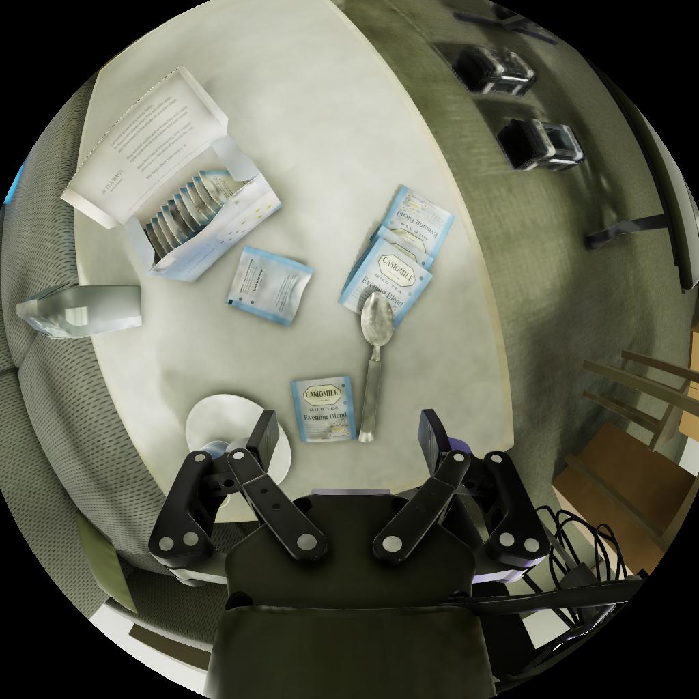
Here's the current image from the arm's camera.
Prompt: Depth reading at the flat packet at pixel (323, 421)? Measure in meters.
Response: 0.279

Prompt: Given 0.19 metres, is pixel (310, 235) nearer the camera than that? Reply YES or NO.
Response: NO.

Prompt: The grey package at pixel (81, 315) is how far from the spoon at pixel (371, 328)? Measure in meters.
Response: 0.304

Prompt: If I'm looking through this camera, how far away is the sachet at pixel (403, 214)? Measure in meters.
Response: 0.238

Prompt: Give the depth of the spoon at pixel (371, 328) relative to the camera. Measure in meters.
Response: 0.260

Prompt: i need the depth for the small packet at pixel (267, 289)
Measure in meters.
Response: 0.252

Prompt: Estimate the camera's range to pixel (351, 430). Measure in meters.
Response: 0.284

